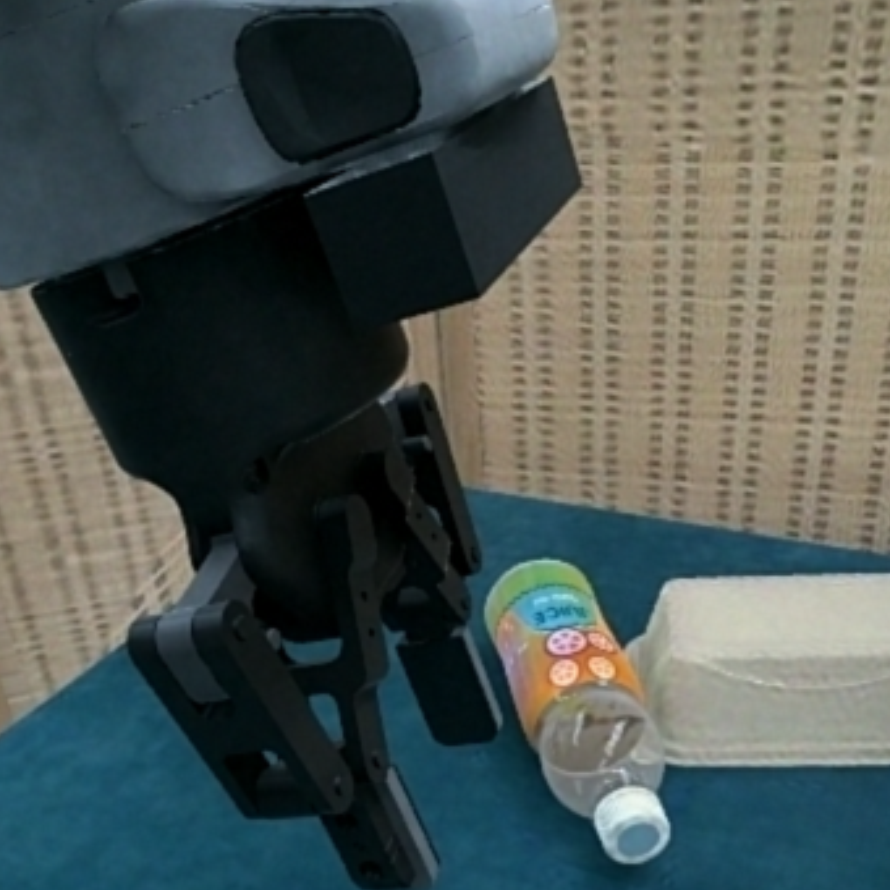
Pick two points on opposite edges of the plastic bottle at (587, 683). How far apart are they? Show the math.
True size ≈ 5.9 cm
Endpoints: (518, 714), (628, 665)
Apparent size = √((628 − 518)² + (714 − 665)²) = 120 px
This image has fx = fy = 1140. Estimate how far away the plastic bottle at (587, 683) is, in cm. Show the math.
Distance from the camera = focal length × true size ÷ apparent size = 1140 × 5.9 ÷ 120 = 56.0 cm
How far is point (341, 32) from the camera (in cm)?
19.3
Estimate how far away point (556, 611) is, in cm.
58.7
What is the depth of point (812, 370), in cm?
95.3
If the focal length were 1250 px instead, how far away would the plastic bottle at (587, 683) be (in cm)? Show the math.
Distance from the camera = focal length × true size ÷ apparent size = 1250 × 5.9 ÷ 120 = 61.5 cm
